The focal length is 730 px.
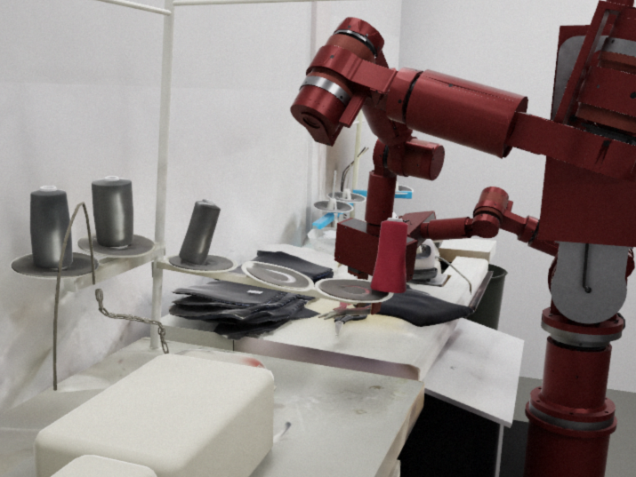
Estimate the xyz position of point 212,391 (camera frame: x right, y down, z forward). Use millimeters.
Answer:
(-123, 178, 835)

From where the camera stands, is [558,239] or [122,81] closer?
[558,239]

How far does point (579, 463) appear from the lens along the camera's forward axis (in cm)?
121.1

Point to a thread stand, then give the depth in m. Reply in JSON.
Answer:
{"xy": [265, 275], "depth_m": 1.158}

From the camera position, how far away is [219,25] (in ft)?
5.379

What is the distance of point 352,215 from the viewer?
238.5 cm

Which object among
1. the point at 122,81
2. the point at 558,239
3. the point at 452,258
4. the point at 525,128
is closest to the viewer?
the point at 525,128

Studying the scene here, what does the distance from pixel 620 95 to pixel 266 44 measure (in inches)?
49.81

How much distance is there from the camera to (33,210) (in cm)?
98.2

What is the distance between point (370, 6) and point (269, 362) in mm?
1900

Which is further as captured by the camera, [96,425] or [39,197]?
[39,197]

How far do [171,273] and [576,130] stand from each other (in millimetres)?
947

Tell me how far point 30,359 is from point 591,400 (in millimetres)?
906

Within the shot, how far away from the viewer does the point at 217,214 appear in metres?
1.190

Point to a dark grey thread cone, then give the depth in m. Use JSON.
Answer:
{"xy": [197, 240], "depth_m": 1.182}

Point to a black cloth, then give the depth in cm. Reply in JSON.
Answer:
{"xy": [419, 313], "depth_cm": 148.8}

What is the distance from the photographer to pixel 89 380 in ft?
3.723

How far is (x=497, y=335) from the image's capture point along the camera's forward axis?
5.696ft

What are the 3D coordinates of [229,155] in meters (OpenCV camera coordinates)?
(-0.212, -0.200, 1.746)

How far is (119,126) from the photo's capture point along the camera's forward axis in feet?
4.279

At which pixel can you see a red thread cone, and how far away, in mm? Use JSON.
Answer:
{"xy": [392, 275], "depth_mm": 1109}
